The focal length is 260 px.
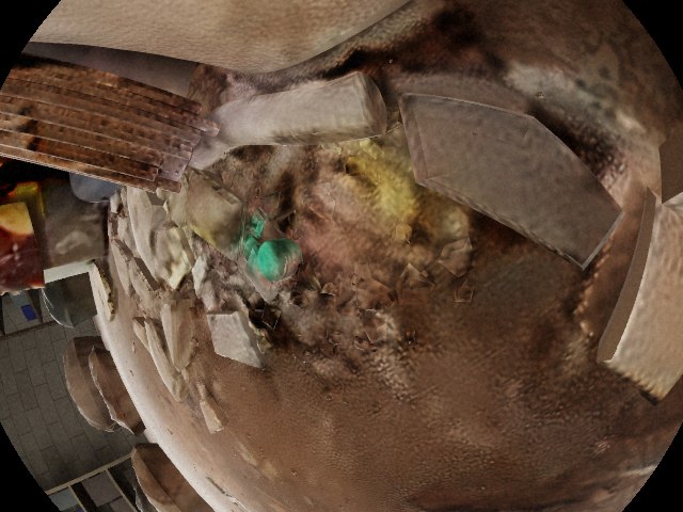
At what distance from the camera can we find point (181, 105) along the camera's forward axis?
11.6cm

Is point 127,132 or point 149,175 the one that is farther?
point 149,175

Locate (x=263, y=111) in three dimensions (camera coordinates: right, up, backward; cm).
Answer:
(-4.4, 8.1, -12.6)

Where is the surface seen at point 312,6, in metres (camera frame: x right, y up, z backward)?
(-0.015, 0.123, -0.087)

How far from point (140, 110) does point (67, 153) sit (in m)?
0.049

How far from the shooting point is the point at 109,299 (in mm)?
407

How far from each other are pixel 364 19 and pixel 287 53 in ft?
0.167

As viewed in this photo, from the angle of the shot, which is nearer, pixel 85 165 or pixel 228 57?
pixel 85 165

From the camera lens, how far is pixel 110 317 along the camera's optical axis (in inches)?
16.22

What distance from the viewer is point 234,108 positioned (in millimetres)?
138

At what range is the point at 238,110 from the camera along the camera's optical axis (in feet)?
0.447

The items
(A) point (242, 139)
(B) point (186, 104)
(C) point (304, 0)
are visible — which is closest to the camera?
(C) point (304, 0)

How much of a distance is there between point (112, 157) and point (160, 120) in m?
0.036

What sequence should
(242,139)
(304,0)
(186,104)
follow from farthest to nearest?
(242,139), (186,104), (304,0)

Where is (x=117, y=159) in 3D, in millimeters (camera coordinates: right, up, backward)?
(-125, 54, -101)

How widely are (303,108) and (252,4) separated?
6.2 centimetres

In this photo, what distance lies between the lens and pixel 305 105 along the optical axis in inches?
4.36

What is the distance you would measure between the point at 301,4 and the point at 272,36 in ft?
0.090

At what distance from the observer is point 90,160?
0.088m

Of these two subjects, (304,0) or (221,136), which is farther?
(221,136)

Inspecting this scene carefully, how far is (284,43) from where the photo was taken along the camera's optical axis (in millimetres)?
112

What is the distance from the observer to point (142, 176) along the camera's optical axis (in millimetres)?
115

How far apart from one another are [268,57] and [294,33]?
0.028 m
